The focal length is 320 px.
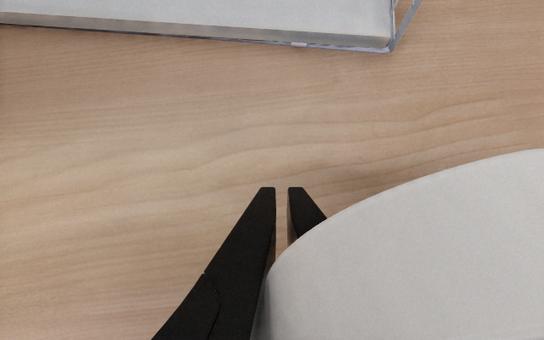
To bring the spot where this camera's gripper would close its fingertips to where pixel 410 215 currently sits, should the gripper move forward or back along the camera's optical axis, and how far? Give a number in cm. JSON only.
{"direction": "back", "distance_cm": 5.2}

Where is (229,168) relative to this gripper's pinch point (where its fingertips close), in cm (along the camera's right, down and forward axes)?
(-2.6, -1.0, 8.6)

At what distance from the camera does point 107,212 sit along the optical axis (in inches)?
6.57

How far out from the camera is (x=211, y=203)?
0.170m

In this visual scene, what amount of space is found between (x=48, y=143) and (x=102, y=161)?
33 mm

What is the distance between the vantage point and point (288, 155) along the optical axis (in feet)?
0.587

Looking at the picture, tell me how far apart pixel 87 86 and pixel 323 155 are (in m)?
0.145

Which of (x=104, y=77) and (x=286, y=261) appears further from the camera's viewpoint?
(x=104, y=77)

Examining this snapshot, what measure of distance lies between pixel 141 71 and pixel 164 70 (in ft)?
0.045

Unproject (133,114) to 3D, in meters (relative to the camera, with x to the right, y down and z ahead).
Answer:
(-0.081, -0.032, 0.184)

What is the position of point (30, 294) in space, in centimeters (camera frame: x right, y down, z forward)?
(-11.8, 6.1, 15.4)

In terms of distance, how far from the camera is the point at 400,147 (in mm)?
182

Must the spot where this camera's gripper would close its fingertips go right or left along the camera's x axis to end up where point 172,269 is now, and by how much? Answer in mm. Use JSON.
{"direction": "left", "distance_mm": 52}

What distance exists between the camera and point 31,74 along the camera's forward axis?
0.625ft

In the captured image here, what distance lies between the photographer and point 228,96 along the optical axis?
0.621 feet

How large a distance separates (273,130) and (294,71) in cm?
4.2

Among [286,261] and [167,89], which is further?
[167,89]

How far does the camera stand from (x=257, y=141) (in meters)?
0.181

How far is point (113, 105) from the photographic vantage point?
186 mm

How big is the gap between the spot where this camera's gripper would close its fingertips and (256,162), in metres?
0.089

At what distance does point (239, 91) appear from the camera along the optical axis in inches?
7.50

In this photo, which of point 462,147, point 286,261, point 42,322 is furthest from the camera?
point 462,147

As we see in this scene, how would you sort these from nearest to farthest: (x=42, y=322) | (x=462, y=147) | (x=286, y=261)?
1. (x=286, y=261)
2. (x=42, y=322)
3. (x=462, y=147)

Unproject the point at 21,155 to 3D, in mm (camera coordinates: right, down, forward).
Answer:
(-138, -8, 175)

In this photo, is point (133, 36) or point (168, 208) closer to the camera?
point (168, 208)

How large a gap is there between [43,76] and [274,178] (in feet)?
0.500

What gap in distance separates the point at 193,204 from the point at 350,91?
0.114m
